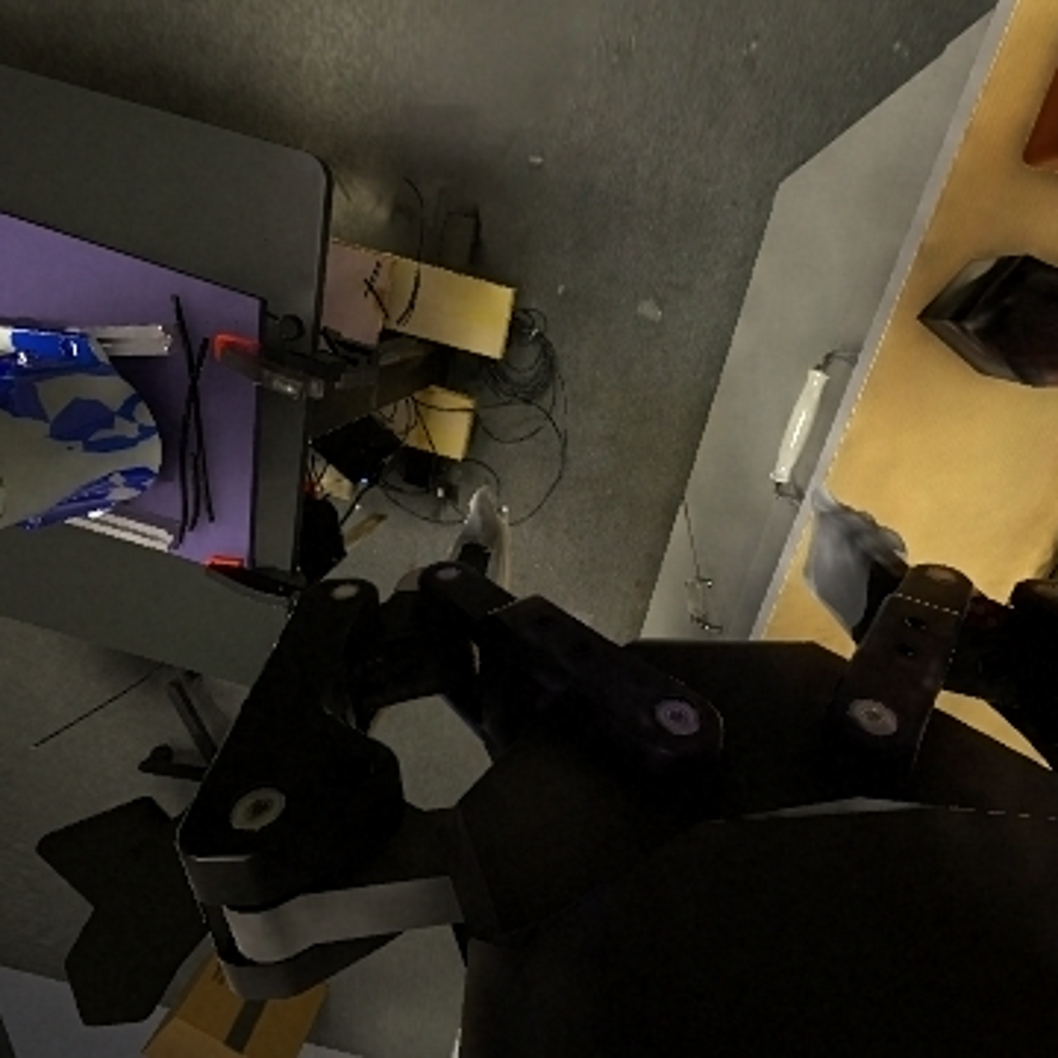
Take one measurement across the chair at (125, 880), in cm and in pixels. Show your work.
True span: about 43.3 cm
Endpoints: (108, 809), (156, 1004)
Span in the image = sqrt((156 - 108)^2 + (1004 - 809)^2) = 201 px
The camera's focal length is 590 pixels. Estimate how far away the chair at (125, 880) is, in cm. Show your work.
Depth = focal length * true span / span in the image = 590 * 43.3 / 201 = 127.1 cm
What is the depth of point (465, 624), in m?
0.102
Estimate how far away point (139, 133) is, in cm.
51.2
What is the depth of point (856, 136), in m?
0.651
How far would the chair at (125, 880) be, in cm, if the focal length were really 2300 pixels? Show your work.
Depth = focal length * true span / span in the image = 2300 * 43.3 / 201 = 495.5 cm
